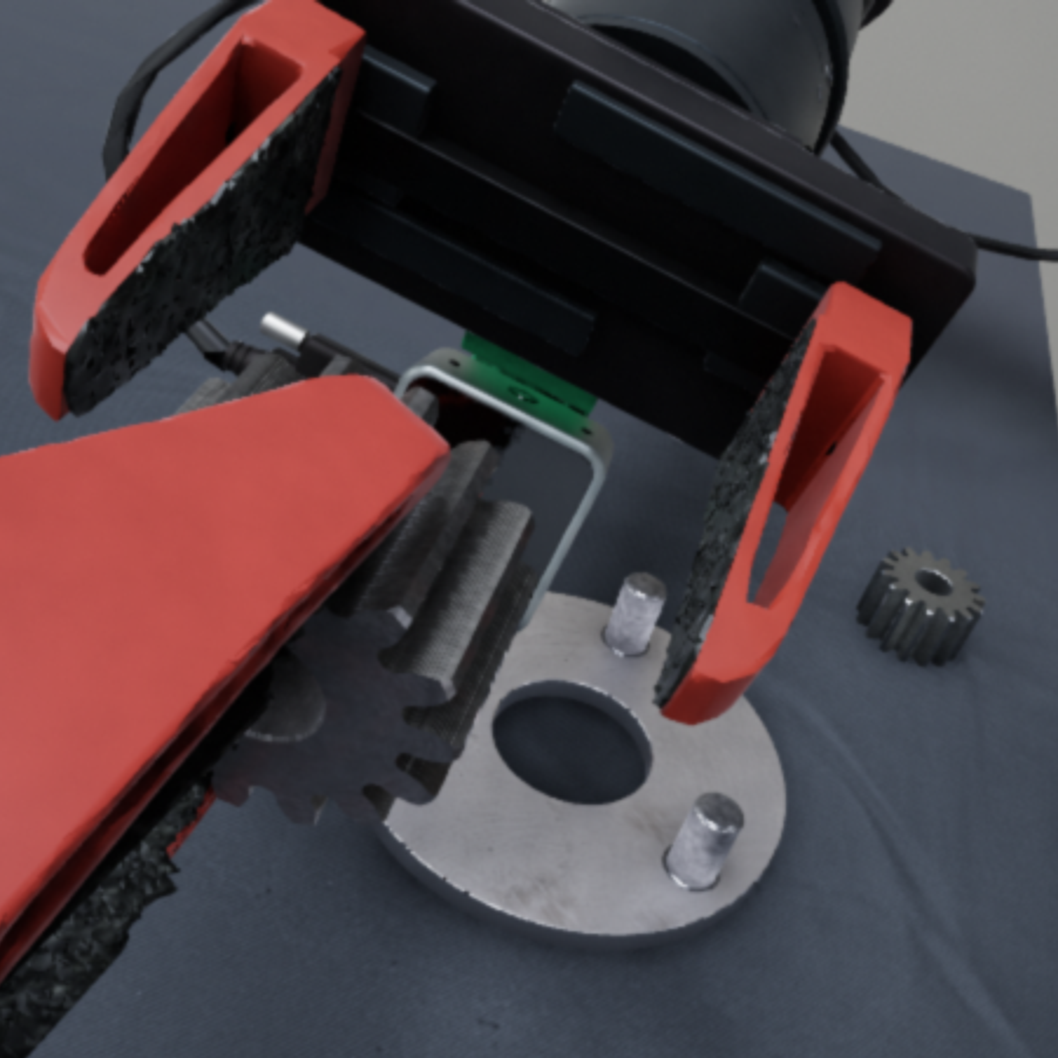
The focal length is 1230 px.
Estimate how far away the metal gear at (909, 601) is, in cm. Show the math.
Real size ≈ 4.2 cm
Endpoints: (870, 579), (968, 636)
Size in the image = sqrt((968 - 870)^2 + (636 - 579)^2) = 113 px
Depth = focal length * real size / size in the image = 1230 * 4.2 / 113 = 45.7 cm
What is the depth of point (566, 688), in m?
0.398
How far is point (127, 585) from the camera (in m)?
0.076
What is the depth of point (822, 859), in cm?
37.6
